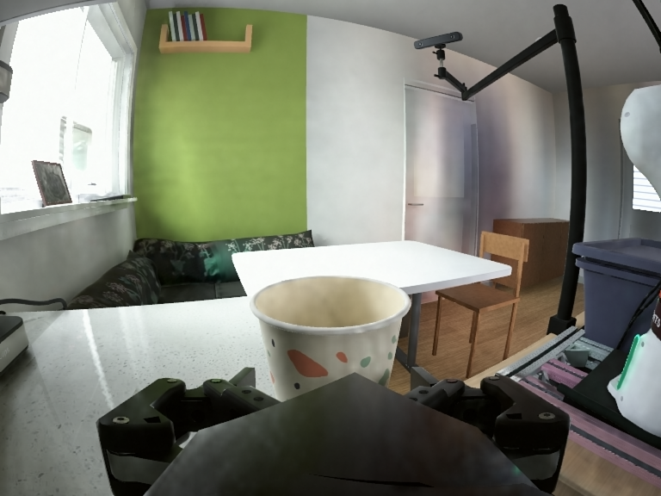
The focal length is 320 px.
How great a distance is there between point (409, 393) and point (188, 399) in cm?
8.7

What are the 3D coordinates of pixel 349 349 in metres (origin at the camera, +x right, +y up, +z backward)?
(0.009, -0.045, -0.141)

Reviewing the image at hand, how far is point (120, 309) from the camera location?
1.404ft

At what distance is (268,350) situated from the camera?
161mm

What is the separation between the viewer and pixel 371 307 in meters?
0.21

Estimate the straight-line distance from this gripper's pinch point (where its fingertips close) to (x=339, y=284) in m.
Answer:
0.07

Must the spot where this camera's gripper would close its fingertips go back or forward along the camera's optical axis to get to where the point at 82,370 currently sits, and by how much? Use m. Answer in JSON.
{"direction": "forward", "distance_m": 0.073}

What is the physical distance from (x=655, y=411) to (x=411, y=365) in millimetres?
1749

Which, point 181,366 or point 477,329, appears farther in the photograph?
point 477,329

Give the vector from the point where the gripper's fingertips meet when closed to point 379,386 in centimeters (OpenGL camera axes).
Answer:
(0.8, 5.2, 12.3)

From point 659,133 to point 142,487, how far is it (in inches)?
17.08

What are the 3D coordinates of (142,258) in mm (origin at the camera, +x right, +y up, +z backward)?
(-1043, -60, -1596)

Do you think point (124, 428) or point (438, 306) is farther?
point (438, 306)

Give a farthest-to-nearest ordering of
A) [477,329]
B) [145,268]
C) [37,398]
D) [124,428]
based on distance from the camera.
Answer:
[477,329] > [145,268] > [37,398] > [124,428]

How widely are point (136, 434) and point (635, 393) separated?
46.3 cm

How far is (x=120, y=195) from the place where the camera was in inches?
48.64

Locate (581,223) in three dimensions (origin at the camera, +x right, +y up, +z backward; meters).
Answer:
(0.503, 0.049, -0.516)

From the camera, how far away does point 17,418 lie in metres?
0.16

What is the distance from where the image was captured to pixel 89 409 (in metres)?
0.20

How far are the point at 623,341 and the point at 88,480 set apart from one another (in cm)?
72.7

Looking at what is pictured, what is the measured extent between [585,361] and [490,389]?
20.31 inches

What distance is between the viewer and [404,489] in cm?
2.3

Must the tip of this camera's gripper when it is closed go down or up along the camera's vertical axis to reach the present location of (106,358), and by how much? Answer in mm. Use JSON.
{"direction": "down", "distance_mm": 44}

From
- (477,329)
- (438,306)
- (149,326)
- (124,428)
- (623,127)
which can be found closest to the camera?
(124,428)

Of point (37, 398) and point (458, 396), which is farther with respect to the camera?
point (37, 398)

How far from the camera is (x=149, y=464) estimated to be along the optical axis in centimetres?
6.6

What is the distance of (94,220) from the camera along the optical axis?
46.18 inches
